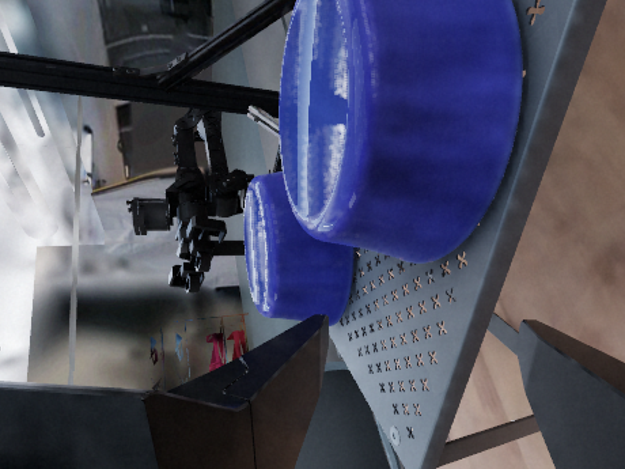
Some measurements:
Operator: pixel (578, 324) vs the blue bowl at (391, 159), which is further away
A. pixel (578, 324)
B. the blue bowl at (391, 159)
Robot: A. pixel (578, 324)
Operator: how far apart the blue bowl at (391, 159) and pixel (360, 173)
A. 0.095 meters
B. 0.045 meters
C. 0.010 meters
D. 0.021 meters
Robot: C. 0.010 meters
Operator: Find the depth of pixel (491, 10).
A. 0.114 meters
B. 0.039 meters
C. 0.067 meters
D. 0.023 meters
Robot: A. 0.114 meters
